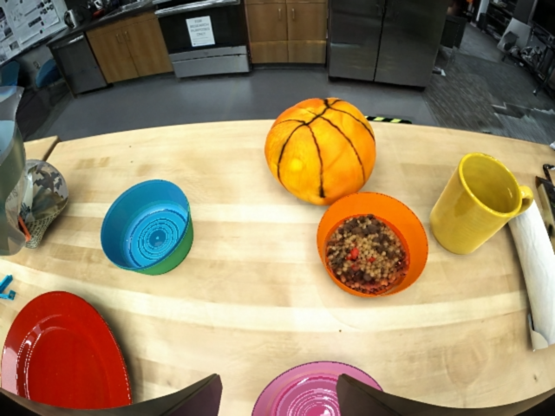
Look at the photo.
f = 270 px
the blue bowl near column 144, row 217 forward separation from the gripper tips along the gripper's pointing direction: 0.248 m
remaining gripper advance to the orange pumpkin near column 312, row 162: 0.207 m
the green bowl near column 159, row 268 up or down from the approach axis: down
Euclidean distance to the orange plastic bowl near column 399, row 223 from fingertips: 0.247 m
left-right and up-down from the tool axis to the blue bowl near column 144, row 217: 0.183 m to the left; 0.021 m down
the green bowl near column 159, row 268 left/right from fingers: 0.131 m to the left
